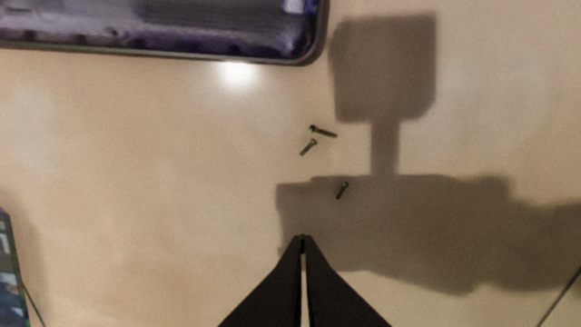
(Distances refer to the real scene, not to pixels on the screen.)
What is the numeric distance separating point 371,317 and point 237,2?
0.120m

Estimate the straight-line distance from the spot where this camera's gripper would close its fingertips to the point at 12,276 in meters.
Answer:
0.216

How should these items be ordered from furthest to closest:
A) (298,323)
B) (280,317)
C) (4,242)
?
(4,242) → (298,323) → (280,317)

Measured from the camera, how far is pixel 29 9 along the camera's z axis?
9.2 centimetres

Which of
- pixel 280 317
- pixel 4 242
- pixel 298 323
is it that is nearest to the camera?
pixel 280 317

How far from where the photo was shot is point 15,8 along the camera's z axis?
0.302 feet

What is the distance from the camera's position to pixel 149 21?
0.094m

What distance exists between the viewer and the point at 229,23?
94 mm

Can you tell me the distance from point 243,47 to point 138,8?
0.158 ft

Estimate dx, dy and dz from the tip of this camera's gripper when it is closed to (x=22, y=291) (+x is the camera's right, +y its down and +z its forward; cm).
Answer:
(-20.9, 5.5, 5.5)

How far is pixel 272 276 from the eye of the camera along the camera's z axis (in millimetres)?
67

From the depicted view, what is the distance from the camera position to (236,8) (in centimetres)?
9.4

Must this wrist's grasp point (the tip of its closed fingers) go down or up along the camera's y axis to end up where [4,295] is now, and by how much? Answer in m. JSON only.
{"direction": "down", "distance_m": 0.058}

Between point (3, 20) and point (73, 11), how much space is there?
0.029 meters

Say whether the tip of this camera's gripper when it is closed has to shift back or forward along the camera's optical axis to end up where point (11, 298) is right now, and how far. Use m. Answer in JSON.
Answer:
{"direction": "forward", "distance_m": 0.055}

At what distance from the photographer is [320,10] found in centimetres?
8.5

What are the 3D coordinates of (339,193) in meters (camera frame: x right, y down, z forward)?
(0.028, 0.017, 0.124)

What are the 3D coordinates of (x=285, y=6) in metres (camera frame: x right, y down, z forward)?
(-0.002, -0.068, 0.094)

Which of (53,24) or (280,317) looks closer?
(280,317)

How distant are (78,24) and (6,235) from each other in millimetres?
153

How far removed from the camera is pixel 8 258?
0.491 ft

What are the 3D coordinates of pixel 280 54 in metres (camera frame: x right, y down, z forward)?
(-0.004, -0.047, 0.093)

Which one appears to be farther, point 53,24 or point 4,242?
point 4,242

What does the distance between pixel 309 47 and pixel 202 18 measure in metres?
0.048

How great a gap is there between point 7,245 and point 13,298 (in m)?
0.054

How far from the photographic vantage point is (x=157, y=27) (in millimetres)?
94
